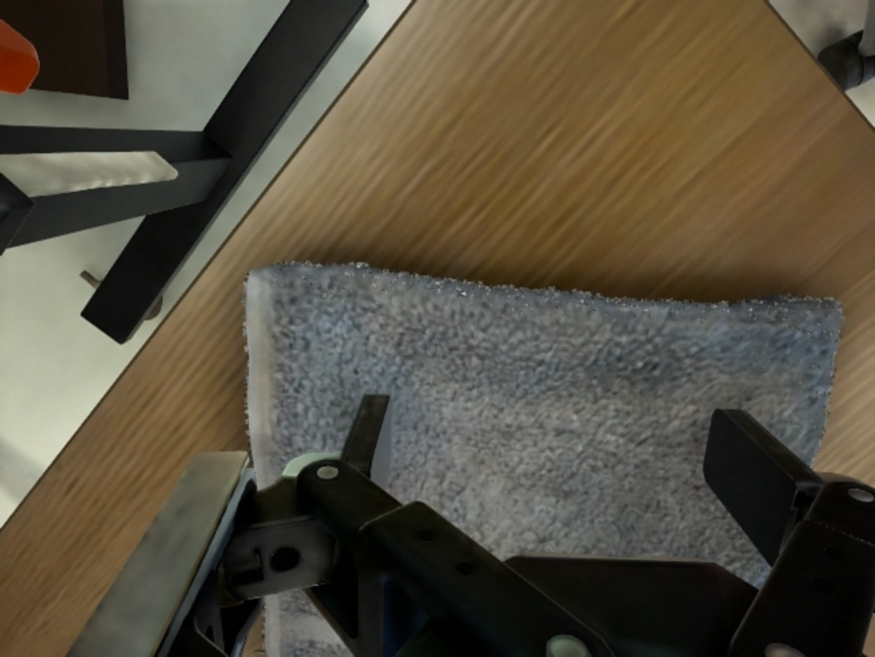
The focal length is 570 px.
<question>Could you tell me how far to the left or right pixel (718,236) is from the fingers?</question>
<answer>Right 5.3cm</answer>
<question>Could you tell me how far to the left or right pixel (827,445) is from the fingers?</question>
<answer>Right 10.0cm</answer>
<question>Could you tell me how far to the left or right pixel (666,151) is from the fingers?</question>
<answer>Right 3.5cm</answer>
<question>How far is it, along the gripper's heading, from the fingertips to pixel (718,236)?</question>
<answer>About 2.2cm</answer>
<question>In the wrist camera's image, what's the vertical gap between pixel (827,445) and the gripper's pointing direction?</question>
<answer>Down 2.1cm</answer>
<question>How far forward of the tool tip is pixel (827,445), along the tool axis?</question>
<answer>About 2.3cm</answer>
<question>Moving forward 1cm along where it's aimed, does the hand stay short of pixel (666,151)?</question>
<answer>Yes</answer>
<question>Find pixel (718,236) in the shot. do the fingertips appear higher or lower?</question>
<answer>Lower</answer>
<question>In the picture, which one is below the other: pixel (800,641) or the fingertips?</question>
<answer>Pixel (800,641)</answer>
